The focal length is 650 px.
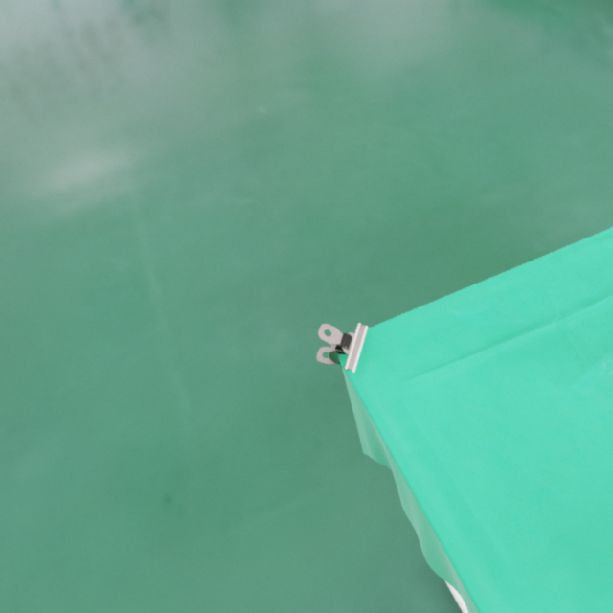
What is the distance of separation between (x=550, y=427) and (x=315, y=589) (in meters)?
0.794

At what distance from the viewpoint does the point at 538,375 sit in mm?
756

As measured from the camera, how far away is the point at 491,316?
833 millimetres

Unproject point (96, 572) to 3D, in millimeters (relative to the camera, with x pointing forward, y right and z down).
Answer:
(1424, -463, 585)

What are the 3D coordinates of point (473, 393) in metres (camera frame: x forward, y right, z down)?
(0.754, 0.195, 0.101)

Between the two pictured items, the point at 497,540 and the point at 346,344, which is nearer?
the point at 497,540

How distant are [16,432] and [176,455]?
1.585ft

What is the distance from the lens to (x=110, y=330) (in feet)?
6.474

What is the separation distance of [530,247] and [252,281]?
2.774 ft

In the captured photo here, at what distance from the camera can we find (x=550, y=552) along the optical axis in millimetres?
613

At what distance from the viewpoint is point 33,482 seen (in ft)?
5.326

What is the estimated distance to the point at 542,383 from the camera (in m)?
0.748

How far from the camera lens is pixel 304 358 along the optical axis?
1761mm

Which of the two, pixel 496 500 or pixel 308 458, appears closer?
pixel 496 500

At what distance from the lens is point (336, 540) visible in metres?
1.381

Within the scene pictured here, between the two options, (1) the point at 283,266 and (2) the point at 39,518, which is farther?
(1) the point at 283,266

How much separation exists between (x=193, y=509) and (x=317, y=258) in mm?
885
